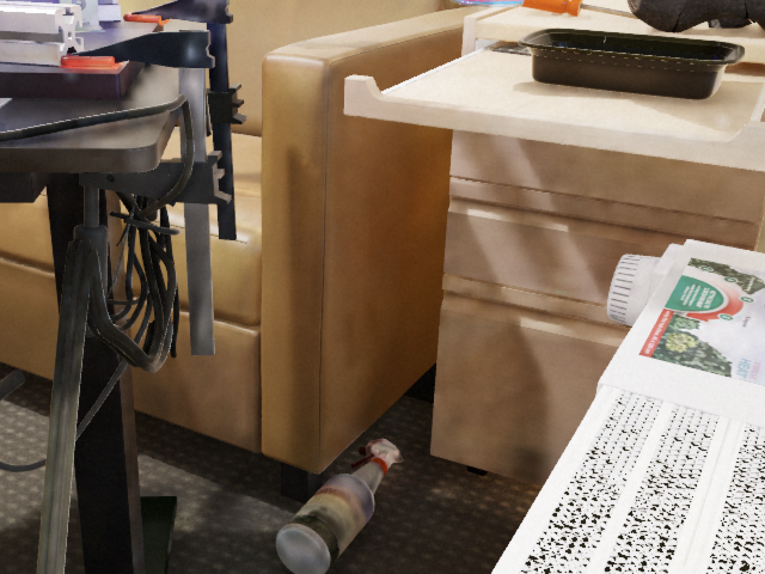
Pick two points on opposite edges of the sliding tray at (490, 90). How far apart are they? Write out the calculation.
Actual size ~ 39.3 cm
Edge pixels: (344, 80), (761, 117)
Size in pixels = sqrt((761 - 344)**2 + (117 - 80)**2) = 419 px
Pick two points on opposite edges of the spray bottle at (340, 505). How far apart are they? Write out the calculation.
Actual size ~ 8.3 cm
Edge pixels: (321, 487), (363, 527)
Size in pixels = sqrt((363 - 321)**2 + (527 - 487)**2) = 58 px
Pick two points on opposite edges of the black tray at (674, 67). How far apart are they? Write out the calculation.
Actual size ~ 18.9 cm
Edge pixels: (531, 54), (724, 72)
Size in pixels = sqrt((724 - 531)**2 + (72 - 54)**2) = 194 px
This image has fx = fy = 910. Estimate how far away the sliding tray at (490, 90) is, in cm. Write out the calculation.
Depth = focal length * actual size / size in pixels = 910 * 39.3 / 419 = 85.4 cm
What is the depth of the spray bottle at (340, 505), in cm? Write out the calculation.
Depth = focal length * actual size / size in pixels = 910 * 8.3 / 58 = 130.2 cm
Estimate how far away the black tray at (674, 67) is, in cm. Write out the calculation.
Depth = focal length * actual size / size in pixels = 910 * 18.9 / 194 = 88.7 cm
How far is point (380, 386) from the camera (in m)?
1.44
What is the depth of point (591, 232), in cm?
117.4
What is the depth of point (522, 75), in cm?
101.9
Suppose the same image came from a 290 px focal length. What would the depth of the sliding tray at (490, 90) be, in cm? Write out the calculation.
Depth = focal length * actual size / size in pixels = 290 * 39.3 / 419 = 27.2 cm
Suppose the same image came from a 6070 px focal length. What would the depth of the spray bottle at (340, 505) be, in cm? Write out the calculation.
Depth = focal length * actual size / size in pixels = 6070 * 8.3 / 58 = 868.6 cm
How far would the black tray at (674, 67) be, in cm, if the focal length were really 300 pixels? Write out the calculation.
Depth = focal length * actual size / size in pixels = 300 * 18.9 / 194 = 29.2 cm
